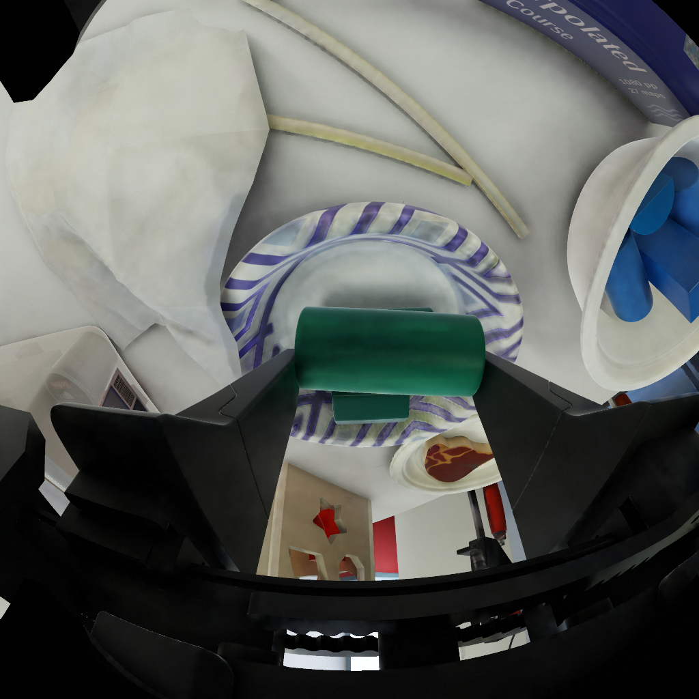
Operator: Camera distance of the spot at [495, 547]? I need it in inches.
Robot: 11.4 inches
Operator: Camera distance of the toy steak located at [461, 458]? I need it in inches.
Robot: 10.2 inches
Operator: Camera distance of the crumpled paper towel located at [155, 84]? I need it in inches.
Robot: 3.1 inches
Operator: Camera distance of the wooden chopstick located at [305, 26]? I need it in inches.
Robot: 3.0 inches
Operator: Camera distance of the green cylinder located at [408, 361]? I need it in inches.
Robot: 3.7 inches
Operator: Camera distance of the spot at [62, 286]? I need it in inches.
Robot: 5.9 inches
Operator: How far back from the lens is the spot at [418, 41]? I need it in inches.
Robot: 3.2 inches
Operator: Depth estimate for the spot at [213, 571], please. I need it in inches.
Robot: 1.6 inches
